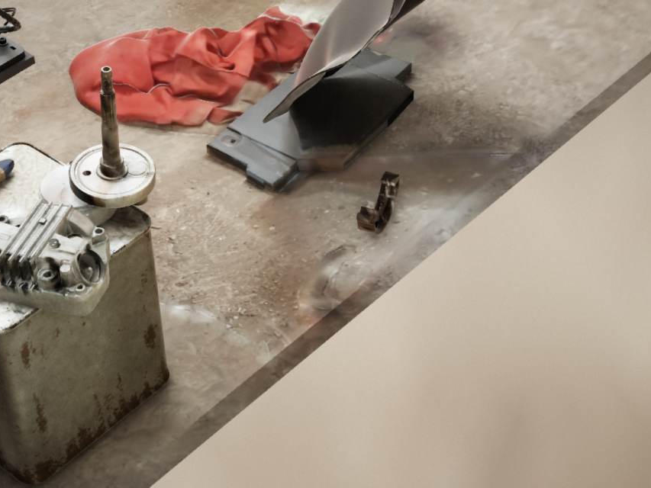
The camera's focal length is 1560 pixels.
1. Please tell me the depth of the dark brake shoe @ (388, 192) as seen from the camera. Roughly is fine.
218 cm
2. How far do you reckon the spot at pixel (155, 44) is from the silver disc @ (128, 181)? Roughly is fine.
66 cm
3. How far does the camera sit from the silver disc @ (128, 181)? Roughly is fine.
177 cm
4. Tell me how far into the scene the spot at pixel (74, 313) sits, measured from the camera. Roughly is fine.
168 cm
